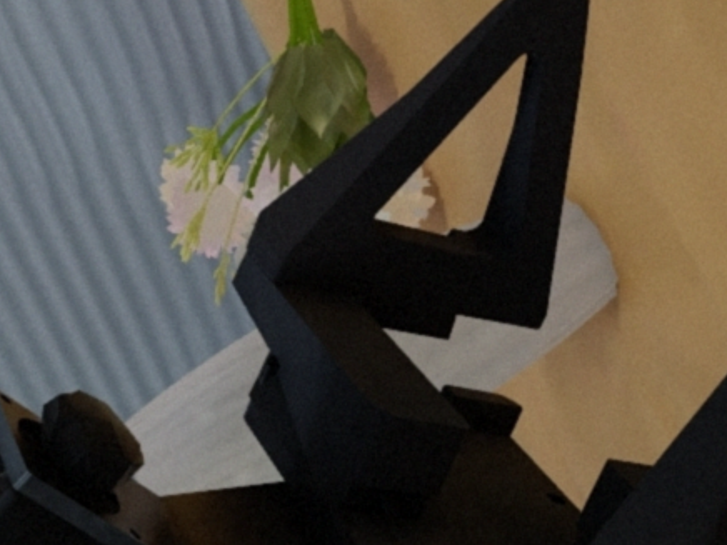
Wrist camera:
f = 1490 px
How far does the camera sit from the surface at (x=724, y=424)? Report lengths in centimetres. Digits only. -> 20.3
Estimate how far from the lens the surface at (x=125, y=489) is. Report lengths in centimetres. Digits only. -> 24.4
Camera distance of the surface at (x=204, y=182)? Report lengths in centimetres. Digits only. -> 78.6
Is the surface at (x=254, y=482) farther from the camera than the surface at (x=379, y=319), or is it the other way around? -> surface at (x=254, y=482)
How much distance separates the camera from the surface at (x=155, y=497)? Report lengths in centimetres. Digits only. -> 25.3
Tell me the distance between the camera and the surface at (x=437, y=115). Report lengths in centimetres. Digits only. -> 29.1
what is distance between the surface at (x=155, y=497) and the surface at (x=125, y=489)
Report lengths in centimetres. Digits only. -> 1.1
